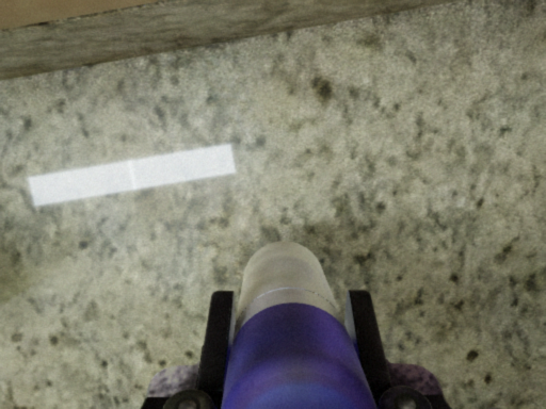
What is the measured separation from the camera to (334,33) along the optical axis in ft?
0.830

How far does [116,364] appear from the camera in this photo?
273 millimetres

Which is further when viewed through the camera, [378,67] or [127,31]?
[378,67]

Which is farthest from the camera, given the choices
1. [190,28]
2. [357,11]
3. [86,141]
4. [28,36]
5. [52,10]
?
[86,141]

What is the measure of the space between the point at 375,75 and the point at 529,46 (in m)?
0.083

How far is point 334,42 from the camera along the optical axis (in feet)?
0.832

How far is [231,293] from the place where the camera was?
0.144 meters

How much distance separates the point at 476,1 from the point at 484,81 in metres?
0.042

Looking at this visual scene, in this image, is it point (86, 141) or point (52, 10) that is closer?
point (52, 10)

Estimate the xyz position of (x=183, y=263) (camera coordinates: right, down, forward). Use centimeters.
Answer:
(-4.9, 3.3, 26.6)

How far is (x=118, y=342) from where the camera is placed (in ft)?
0.889

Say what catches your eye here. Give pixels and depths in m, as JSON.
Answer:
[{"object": "lotion bottle", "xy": [273, 274], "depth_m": 0.165}]

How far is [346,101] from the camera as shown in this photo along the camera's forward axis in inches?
10.13

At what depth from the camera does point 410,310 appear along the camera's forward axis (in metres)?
0.272

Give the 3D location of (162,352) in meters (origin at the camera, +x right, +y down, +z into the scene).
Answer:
(-0.063, 0.084, 0.272)

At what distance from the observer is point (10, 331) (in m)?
0.269

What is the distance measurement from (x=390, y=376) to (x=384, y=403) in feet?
0.046

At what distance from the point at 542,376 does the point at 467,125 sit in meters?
0.153
